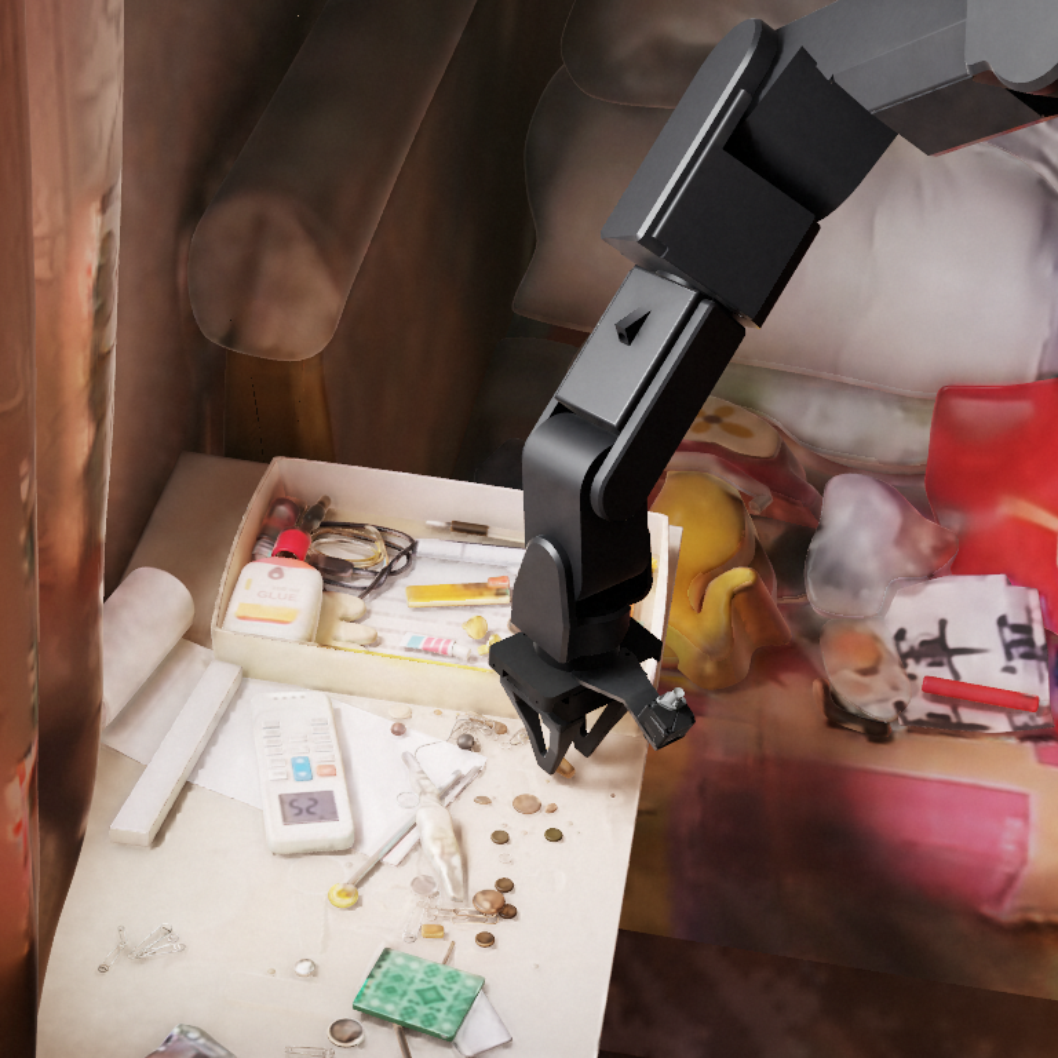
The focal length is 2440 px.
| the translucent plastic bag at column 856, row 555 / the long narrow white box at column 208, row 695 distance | 2.7 feet |
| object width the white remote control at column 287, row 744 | 0.2 feet |
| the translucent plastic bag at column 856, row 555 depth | 7.7 feet |
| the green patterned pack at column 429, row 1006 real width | 0.2 feet |
